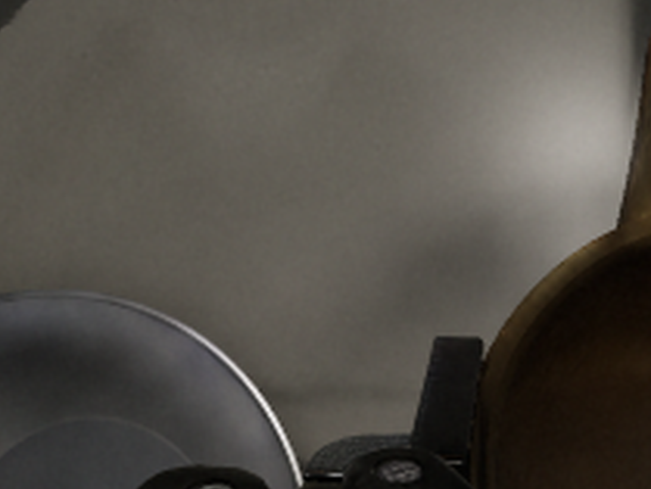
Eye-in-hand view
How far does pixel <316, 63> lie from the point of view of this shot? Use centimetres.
30.9 cm.
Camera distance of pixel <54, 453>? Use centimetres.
30.4 cm.
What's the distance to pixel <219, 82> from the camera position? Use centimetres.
31.5 cm.
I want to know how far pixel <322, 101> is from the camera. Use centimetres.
30.7 cm.
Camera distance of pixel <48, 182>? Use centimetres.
32.2 cm.
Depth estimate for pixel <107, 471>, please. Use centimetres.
30.0 cm.
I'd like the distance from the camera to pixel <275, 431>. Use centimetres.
26.4 cm.
